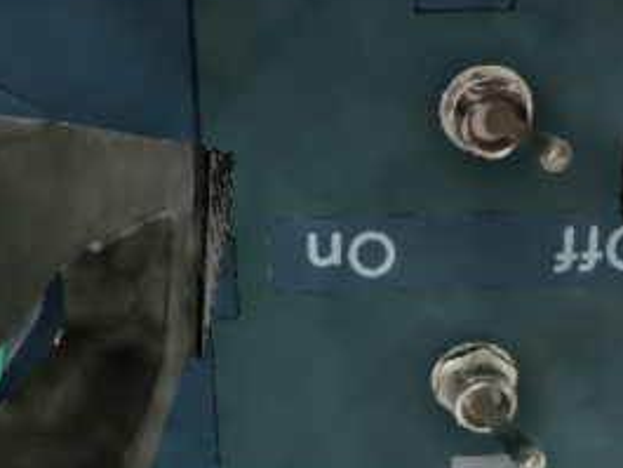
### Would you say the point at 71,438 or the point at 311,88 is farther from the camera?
point at 311,88

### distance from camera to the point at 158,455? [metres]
0.17

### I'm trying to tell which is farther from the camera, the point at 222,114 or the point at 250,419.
point at 250,419

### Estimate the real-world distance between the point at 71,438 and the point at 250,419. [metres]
0.09

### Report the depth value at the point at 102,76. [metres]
0.13

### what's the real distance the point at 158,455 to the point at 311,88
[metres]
0.08

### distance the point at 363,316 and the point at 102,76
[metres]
0.06

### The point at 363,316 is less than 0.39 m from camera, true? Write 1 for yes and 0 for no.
1

